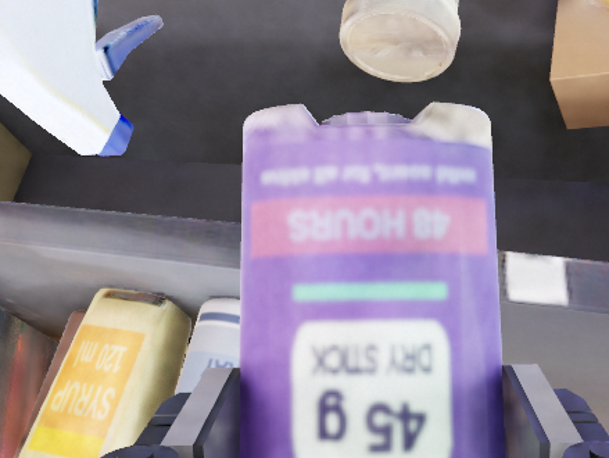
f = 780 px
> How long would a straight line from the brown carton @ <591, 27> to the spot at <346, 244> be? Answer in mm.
Just about 255 millimetres.
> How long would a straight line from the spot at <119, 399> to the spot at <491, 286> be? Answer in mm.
Just about 207 millimetres.
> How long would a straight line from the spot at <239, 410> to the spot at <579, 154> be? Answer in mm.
Just about 408 millimetres.
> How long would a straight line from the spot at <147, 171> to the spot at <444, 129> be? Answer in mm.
Just about 511 millimetres.
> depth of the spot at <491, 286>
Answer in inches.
Roughly 5.8 inches.
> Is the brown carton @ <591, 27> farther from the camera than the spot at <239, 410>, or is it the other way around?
I'd go with the brown carton @ <591, 27>.
